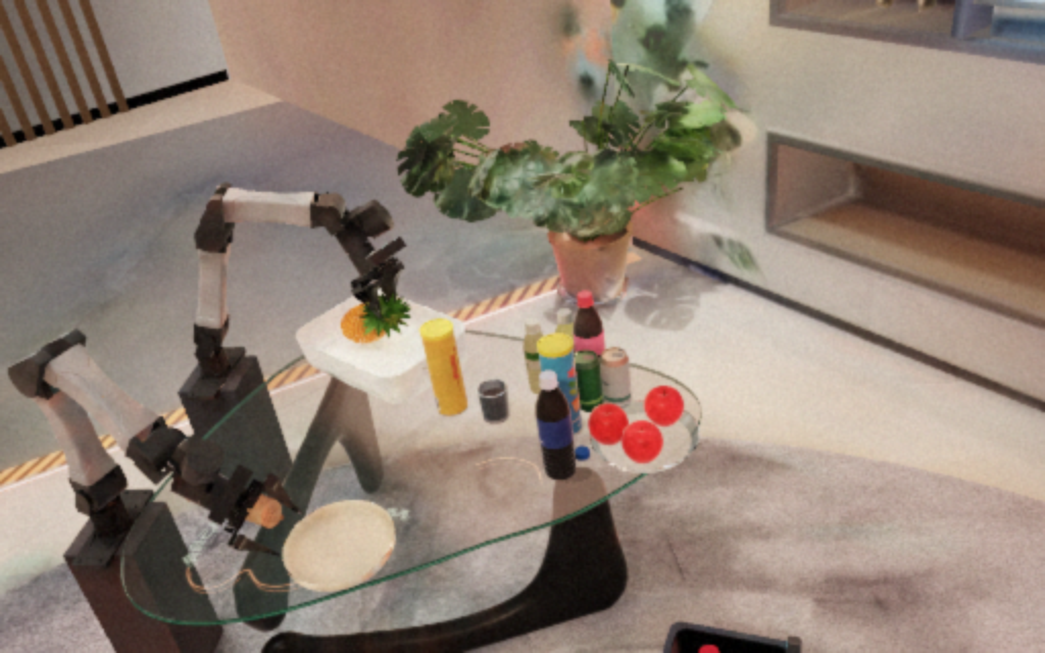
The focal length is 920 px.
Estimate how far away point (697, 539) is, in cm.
203.4
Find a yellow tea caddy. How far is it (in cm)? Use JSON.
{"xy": [445, 374], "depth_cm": 183.6}
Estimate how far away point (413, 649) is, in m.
1.804
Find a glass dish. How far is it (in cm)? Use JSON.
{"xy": [678, 439], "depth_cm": 173.1}
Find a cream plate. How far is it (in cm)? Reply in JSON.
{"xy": [319, 560], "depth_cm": 158.4}
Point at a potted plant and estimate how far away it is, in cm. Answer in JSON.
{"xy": [576, 188], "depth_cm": 238.6}
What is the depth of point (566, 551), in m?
1.769
